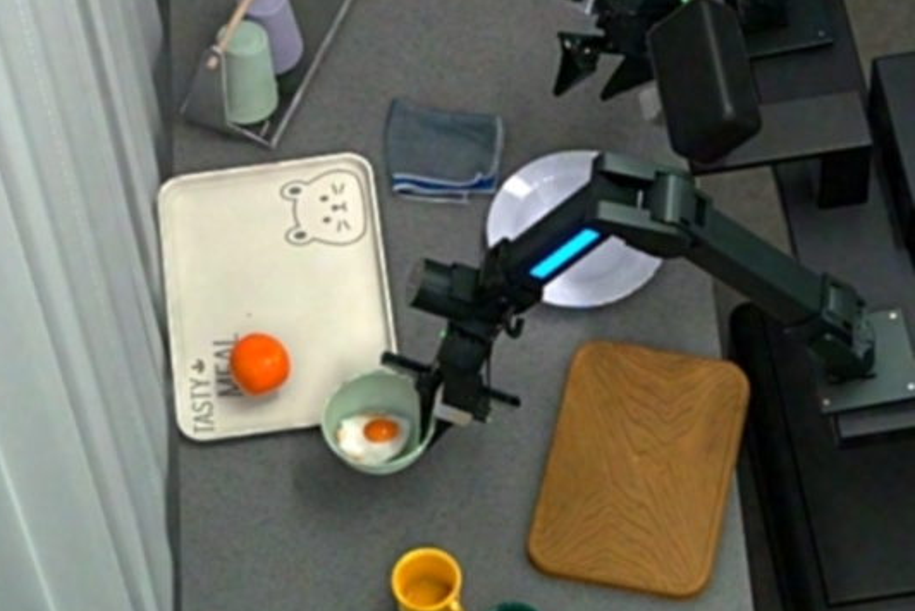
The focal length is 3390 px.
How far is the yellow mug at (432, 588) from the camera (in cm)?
392.0
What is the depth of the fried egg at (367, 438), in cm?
409.6
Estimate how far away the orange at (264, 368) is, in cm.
404.6
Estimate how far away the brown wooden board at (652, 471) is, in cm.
399.5
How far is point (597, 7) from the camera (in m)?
4.038
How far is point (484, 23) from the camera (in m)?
4.400
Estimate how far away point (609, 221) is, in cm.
364.8
